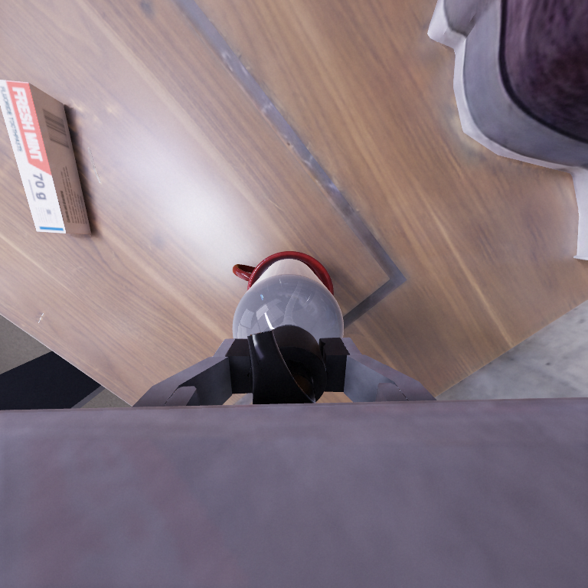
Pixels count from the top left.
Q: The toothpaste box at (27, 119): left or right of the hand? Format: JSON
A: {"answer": "left"}
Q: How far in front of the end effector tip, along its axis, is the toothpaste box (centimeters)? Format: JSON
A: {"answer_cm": 15.4}
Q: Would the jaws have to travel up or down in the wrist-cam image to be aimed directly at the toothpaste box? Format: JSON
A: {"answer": "up"}
